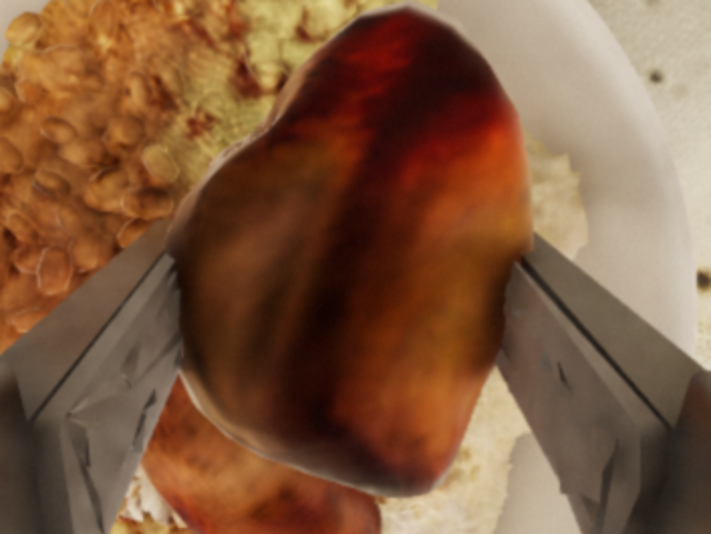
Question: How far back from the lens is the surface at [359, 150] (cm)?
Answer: 5.2 centimetres.

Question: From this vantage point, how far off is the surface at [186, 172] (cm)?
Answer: 10.4 centimetres.

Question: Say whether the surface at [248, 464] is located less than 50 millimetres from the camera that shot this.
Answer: No.

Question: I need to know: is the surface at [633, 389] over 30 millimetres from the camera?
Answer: Yes.

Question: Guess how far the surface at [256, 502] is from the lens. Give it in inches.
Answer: 3.9 inches.

